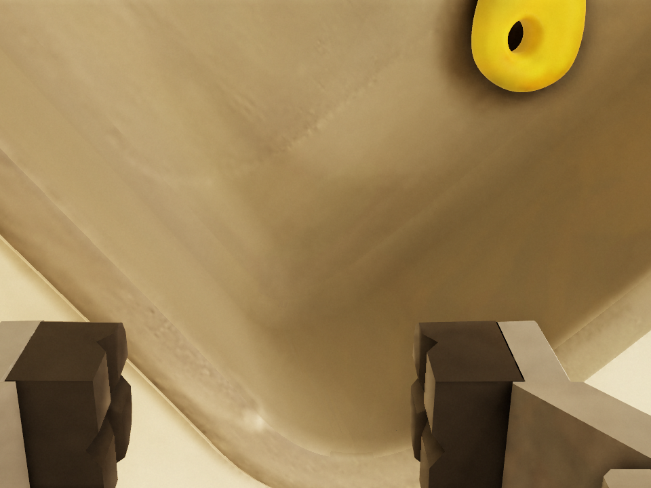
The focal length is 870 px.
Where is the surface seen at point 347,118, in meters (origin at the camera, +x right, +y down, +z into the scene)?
(0.006, -0.033, 0.225)

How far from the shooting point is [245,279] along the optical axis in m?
0.226

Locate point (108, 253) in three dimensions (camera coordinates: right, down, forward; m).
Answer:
(-0.039, 0.002, 0.153)

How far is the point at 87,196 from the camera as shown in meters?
0.163

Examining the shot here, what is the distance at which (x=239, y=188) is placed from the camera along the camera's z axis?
0.226 metres

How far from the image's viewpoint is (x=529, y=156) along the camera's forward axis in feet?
0.734

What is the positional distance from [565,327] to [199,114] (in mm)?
103

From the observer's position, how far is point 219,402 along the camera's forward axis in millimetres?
165

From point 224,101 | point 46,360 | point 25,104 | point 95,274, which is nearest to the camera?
point 46,360

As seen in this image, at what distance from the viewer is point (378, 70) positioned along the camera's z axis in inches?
8.76

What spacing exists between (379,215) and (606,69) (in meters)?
0.069

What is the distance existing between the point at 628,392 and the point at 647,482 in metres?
0.119

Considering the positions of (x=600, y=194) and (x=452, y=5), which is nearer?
(x=600, y=194)

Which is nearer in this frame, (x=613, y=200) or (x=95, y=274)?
(x=95, y=274)

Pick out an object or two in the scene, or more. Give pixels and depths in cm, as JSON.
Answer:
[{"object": "toy knife", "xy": [563, 27], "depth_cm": 21.4}]

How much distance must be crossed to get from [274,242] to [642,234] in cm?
9.4

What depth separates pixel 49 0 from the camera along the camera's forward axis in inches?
7.96

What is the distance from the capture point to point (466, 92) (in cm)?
22.8
